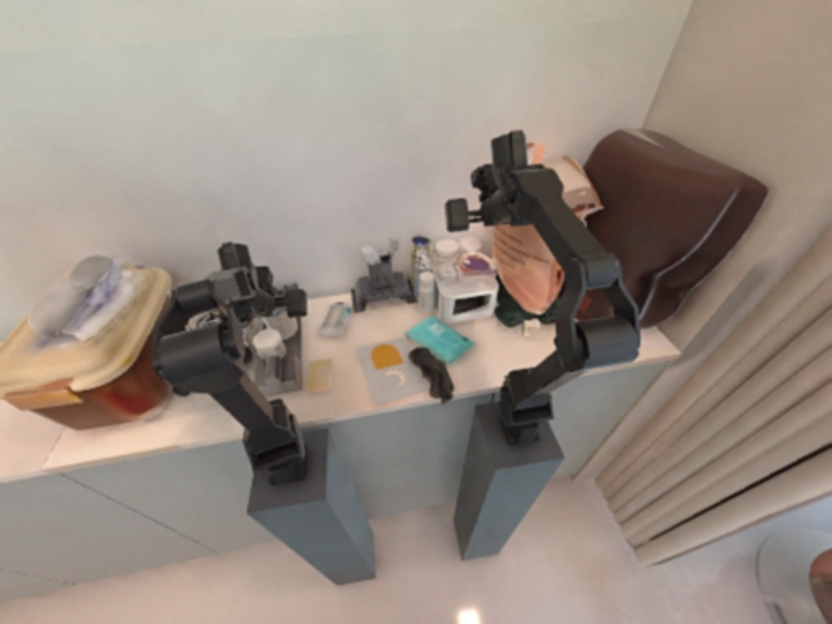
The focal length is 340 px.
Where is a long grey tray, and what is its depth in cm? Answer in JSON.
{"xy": [286, 368], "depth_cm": 77.8}
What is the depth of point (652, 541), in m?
1.159
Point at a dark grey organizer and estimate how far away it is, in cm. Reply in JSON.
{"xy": [397, 290], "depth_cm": 94.8}
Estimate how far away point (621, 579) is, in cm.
122.4
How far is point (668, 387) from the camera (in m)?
0.966
